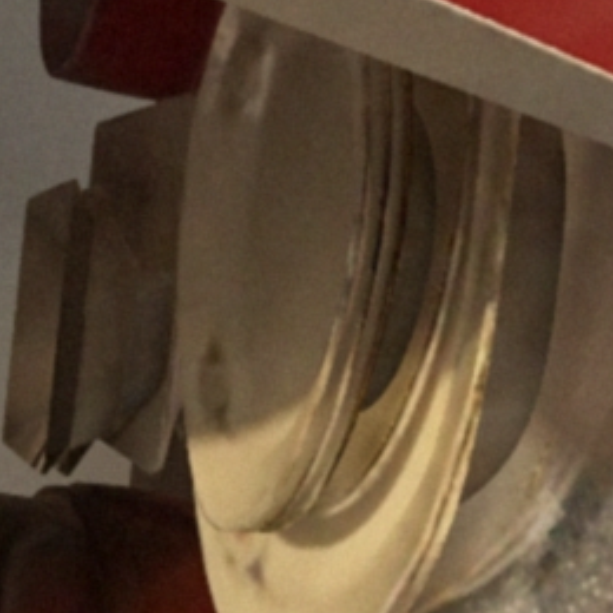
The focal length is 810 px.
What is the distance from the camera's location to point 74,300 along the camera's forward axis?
0.411 meters

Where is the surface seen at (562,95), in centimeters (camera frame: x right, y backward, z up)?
(4.0, -13.8, 3.1)

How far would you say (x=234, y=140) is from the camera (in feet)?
1.114

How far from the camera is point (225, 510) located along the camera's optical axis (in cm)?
28.3

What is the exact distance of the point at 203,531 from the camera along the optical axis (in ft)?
1.141

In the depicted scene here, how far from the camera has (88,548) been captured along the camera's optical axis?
0.381 metres

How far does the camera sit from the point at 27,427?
479 millimetres

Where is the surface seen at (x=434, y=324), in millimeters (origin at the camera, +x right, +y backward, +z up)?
(43, -282, -8)

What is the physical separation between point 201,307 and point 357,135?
0.116m

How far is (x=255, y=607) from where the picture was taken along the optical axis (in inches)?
12.11

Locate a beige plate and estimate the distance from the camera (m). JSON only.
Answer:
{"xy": [312, 194], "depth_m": 0.302}

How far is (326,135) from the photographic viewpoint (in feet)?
0.982
